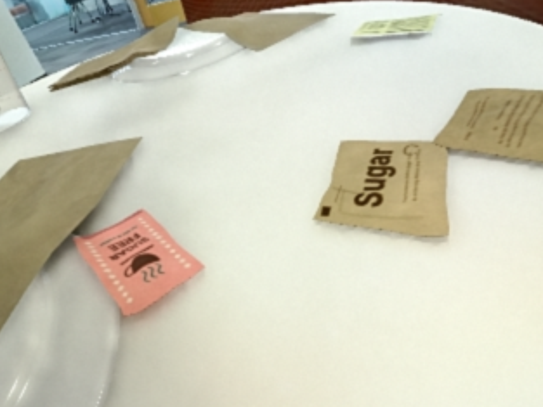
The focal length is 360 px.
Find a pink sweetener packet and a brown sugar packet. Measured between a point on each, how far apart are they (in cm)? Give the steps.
Pink sweetener packet: pixel (151, 253), depth: about 15.7 cm
Brown sugar packet: pixel (356, 198), depth: about 15.2 cm
Offset in the image plane: about 9.1 cm
Depth offset = 15.7 - 15.2 = 0.5 cm
Total distance = sqrt(offset in the image plane^2 + depth offset^2) = sqrt(9.1^2 + 0.5^2) = 9.1 cm
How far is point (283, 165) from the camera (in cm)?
18.9
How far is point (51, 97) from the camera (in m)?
0.407
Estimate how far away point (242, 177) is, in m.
0.190
